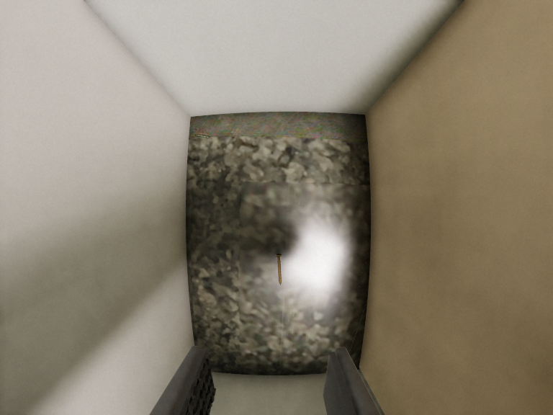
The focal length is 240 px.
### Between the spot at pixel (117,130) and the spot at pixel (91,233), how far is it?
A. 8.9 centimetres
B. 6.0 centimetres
B

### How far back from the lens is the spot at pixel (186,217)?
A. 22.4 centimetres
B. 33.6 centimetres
A

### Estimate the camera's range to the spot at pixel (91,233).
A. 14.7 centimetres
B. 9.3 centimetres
B

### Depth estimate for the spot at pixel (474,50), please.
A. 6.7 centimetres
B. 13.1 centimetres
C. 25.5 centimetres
A

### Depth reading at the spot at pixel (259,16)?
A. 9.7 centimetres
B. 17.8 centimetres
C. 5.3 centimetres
A

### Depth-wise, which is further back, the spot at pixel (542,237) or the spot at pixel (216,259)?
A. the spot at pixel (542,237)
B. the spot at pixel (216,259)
B

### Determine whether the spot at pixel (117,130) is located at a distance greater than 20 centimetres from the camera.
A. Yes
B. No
B

